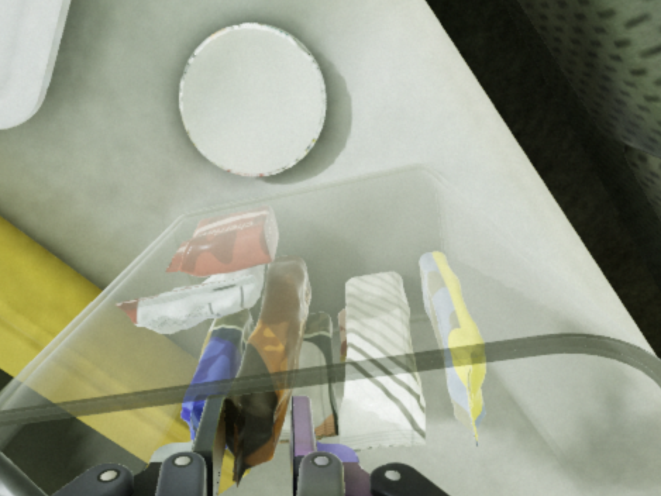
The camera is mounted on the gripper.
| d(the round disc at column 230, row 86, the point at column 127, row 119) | 5.6 cm |
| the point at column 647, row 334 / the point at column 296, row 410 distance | 82.8 cm |
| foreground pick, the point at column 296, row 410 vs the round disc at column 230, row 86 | The point at column 296, row 410 |
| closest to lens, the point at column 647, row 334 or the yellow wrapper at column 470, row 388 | The yellow wrapper at column 470, row 388 |
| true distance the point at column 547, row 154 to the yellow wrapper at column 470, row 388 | 59.5 cm |
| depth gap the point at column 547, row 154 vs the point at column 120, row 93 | 47.5 cm |
